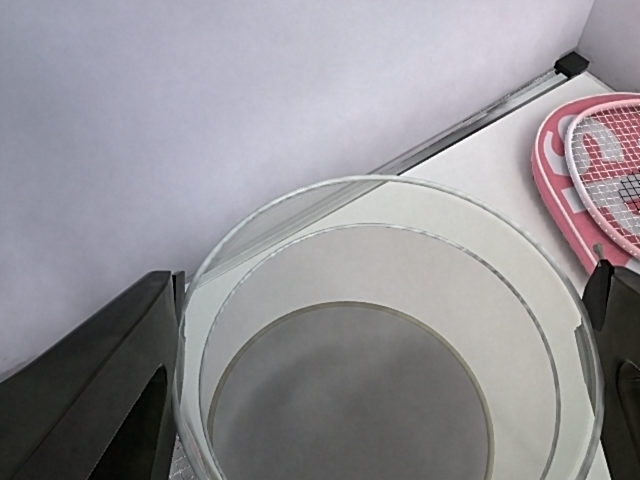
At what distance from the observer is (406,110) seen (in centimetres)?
68.4

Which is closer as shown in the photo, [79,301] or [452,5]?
[79,301]

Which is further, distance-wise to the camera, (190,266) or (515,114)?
(515,114)

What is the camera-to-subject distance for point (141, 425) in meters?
0.088

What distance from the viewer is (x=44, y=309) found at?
543 millimetres

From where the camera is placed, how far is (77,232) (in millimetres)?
505

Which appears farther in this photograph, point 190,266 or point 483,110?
point 483,110

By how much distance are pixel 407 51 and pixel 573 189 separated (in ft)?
0.730

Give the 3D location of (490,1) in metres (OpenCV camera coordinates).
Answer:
(0.173, -0.243, 0.644)

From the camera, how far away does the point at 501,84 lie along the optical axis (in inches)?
30.67

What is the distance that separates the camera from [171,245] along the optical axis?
59.0cm

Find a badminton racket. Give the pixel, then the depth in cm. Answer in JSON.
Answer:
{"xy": [630, 247], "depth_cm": 59.4}

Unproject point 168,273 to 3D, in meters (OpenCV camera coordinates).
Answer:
(-0.023, 0.005, 0.095)

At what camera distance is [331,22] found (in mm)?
522

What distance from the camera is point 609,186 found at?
654 mm

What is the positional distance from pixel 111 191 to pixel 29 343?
0.565ft

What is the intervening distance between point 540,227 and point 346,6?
12.18 inches

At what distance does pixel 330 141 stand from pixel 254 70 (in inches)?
5.87
